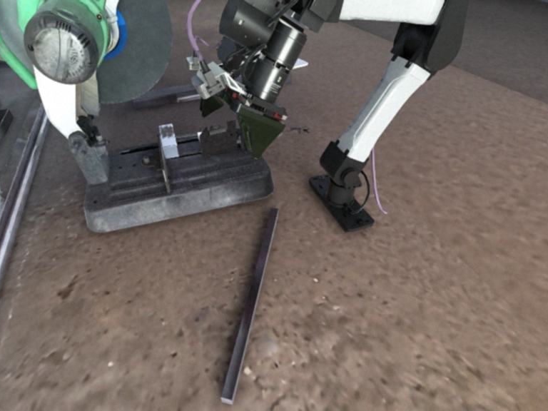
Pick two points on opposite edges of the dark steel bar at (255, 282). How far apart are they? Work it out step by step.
Actual size ≈ 40.3 cm
Endpoints: (226, 403), (274, 208)
Size in the image = √((274 - 226)² + (403 - 208)²) = 201 px
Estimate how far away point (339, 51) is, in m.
1.66
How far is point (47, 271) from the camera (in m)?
0.65
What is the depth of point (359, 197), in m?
0.79
